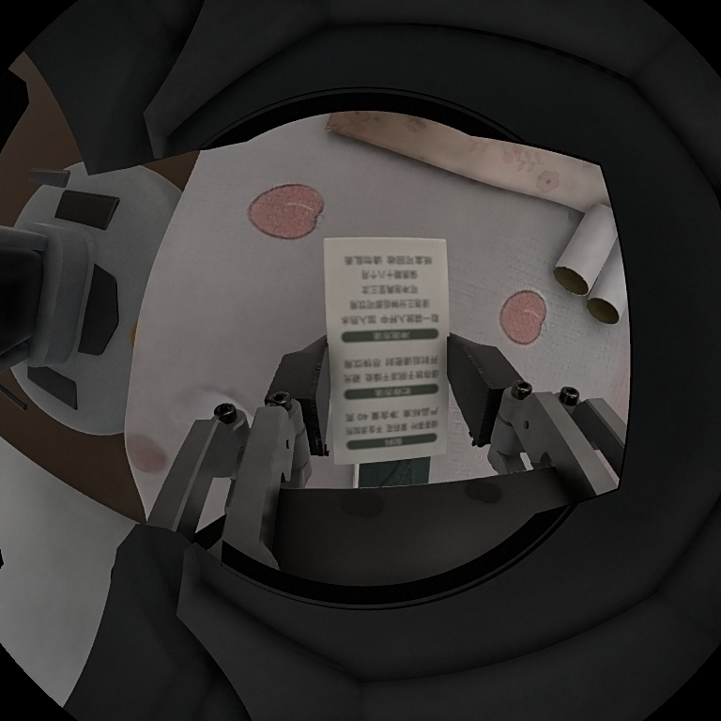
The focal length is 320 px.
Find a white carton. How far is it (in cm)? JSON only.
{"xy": [406, 278], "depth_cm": 11.3}
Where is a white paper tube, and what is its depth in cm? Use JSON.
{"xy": [580, 267], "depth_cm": 24.0}
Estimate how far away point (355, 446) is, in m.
0.121
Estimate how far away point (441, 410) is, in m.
0.122
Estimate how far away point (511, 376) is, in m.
0.082
